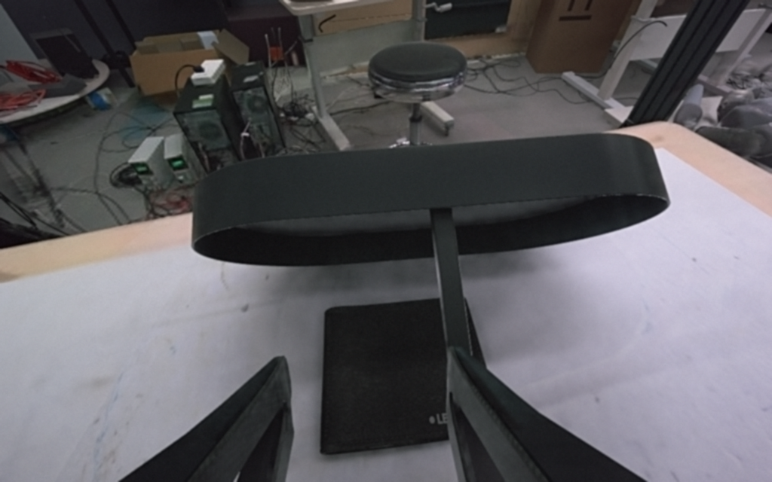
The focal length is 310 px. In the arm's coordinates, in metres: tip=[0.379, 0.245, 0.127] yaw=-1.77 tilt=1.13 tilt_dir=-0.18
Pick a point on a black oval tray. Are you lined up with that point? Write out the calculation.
Black oval tray: at (537, 181)
Spot straight below the gripper: (383, 442)
Offset right in the image ≈ 0.081 m
Offset up in the image ≈ 0.079 m
Image right, in the arm's axes = (cos(yaw), sin(yaw)) = (cos(-1.77), sin(-1.77)) = (-0.198, -0.980)
Image up, in the arm's axes = (-sin(yaw), cos(yaw)) = (0.980, -0.198)
Move = offset right * image right + offset up * image up = 0.081 * (-0.198, -0.980) + 0.079 * (0.980, -0.198) = (0.061, -0.095) m
Goal = tip + move = (0.379, 0.245) + (0.061, -0.095) = (0.440, 0.150) m
Length of the move = sqrt(0.061^2 + (-0.095)^2) = 0.113 m
Lined up (within 0.02 m)? 0.113 >= 0.02, so no
